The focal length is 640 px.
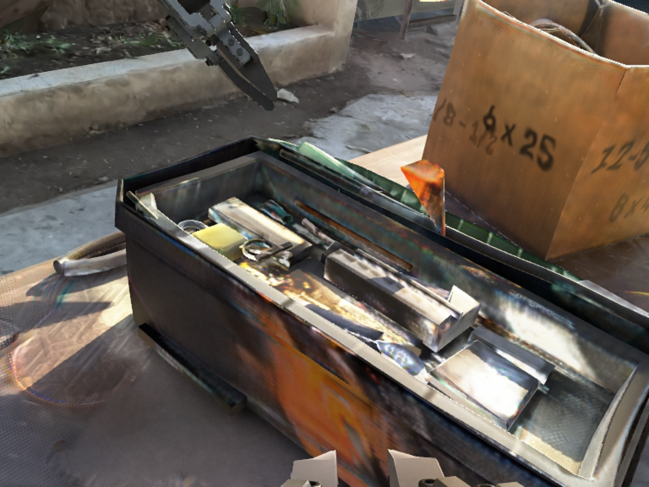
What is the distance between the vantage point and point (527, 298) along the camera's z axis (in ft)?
1.248

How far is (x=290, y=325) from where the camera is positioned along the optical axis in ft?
1.062

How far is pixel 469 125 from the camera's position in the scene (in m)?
0.628

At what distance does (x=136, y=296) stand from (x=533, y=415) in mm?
254

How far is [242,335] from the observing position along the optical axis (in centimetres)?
36.4

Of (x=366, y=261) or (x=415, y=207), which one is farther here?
(x=415, y=207)

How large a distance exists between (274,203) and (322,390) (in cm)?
16.3

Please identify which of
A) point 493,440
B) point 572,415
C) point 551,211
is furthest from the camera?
point 551,211

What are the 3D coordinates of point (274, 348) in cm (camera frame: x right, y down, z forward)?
(-2.7, 5.7, 35.1)

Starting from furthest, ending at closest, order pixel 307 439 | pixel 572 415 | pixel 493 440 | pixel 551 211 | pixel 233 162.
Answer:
pixel 551 211 → pixel 233 162 → pixel 307 439 → pixel 572 415 → pixel 493 440

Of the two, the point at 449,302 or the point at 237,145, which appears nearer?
the point at 449,302

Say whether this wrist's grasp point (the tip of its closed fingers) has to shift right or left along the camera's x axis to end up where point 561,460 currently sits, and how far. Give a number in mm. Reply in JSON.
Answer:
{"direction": "right", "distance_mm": 104}

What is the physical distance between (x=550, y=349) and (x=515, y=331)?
0.074 feet

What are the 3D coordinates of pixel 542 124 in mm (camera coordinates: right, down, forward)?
(185, -101, 549)

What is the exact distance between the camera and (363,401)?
32.2cm

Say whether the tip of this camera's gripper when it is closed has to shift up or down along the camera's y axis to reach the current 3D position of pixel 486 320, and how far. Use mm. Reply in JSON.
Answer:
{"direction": "up", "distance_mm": 27}

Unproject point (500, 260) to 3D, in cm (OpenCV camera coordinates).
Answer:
(10.9, 1.1, 39.8)

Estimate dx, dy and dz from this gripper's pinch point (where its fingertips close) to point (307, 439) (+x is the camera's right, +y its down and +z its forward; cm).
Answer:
(-2.2, 3.8, 14.7)

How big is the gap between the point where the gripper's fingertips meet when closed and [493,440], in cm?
9.2

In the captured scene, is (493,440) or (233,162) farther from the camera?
(233,162)

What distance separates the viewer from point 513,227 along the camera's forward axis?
60.3 centimetres

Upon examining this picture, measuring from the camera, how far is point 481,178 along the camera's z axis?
62.6 centimetres

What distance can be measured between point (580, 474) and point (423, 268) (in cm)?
15.4

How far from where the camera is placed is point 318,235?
0.438 meters

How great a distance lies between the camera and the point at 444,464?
303 mm

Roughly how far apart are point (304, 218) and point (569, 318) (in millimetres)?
182

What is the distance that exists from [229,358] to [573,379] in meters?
0.198
